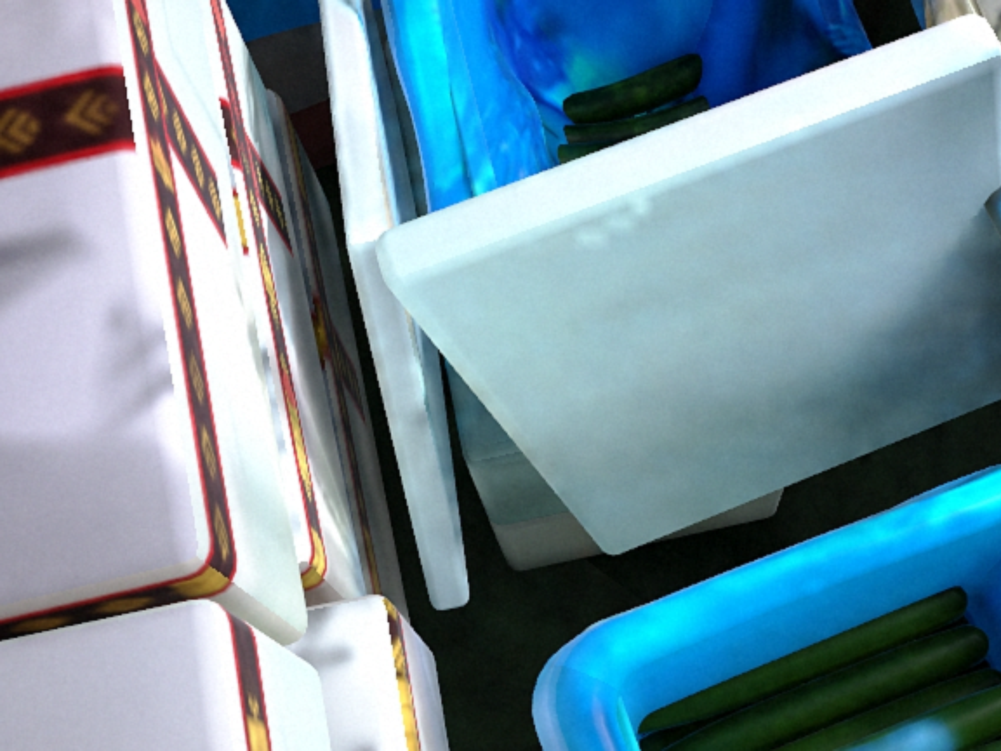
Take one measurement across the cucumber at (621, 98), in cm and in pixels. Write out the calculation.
True size: about 12.1 cm
Edge pixels: (568, 117), (702, 71)
Size in pixels = sqrt((702 - 568)^2 + (117 - 71)^2) = 142 px
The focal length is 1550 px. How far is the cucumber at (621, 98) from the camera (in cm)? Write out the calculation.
Depth = focal length * true size / size in pixels = 1550 * 12.1 / 142 = 132.1 cm
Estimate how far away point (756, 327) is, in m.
1.023
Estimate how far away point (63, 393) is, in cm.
69.5
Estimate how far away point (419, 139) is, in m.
1.127
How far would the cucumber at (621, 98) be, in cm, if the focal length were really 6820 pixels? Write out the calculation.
Depth = focal length * true size / size in pixels = 6820 * 12.1 / 142 = 581.1 cm
